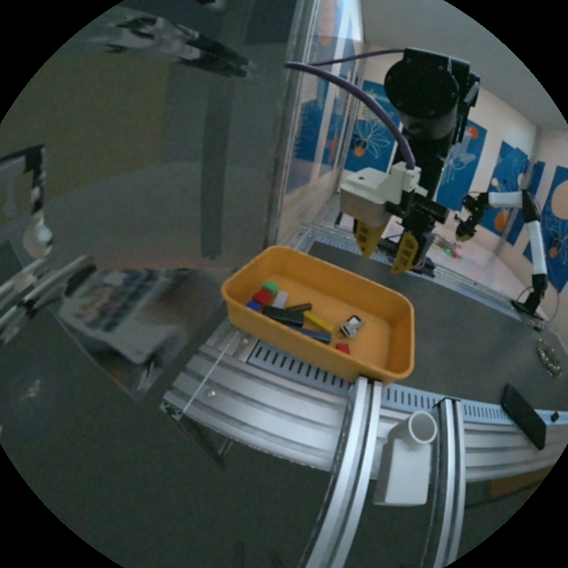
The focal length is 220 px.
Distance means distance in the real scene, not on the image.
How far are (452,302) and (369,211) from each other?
464 mm

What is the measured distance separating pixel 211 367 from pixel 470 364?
0.43 metres

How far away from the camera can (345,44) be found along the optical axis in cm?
39.1

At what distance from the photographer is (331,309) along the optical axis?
357mm

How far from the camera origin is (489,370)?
281 mm

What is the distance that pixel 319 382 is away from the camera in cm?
25.2

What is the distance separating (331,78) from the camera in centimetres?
10.4

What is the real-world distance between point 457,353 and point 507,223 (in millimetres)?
1404

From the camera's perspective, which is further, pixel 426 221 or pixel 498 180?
pixel 498 180

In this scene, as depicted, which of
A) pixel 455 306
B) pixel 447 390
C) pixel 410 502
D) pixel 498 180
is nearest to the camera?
pixel 410 502

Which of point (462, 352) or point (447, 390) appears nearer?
point (447, 390)

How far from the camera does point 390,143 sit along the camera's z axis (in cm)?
101.5

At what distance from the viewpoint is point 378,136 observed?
101.7 cm

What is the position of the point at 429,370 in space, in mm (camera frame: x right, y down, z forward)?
(226, 135, 280)

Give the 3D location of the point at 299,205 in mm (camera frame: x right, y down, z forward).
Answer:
(38, -198, 545)

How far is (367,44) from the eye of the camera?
0.67m

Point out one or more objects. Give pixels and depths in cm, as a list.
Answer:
- black slab (508, 398): 21.5 cm

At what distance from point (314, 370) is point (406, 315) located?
16.7cm
